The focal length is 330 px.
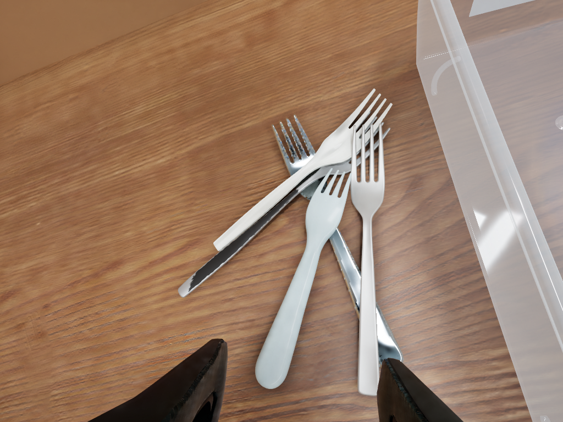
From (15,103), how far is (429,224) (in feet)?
1.459

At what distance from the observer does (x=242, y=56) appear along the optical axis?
31.3 centimetres

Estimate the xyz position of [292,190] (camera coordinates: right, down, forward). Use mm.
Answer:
(9, -16, 260)

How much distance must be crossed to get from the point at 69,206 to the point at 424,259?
1.010 ft

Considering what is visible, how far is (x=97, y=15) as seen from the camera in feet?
1.111

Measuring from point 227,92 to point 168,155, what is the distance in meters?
0.079

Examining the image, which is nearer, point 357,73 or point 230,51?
point 357,73

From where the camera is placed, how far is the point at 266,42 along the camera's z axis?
31.1 centimetres

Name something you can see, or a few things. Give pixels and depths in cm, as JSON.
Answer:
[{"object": "white plastic fork", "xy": [340, 142], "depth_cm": 25.7}, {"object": "silver metal fork", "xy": [344, 262], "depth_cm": 22.8}]

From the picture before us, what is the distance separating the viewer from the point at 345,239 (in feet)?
0.782

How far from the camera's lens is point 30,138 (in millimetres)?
349

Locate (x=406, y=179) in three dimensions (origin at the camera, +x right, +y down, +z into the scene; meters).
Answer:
(0.091, -0.023, 0.241)

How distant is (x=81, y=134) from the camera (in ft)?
1.091

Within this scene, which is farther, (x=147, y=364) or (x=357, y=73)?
(x=357, y=73)

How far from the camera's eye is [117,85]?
13.43 inches

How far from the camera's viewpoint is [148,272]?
268 mm

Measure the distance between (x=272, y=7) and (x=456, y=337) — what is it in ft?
1.055

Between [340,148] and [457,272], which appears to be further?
[340,148]
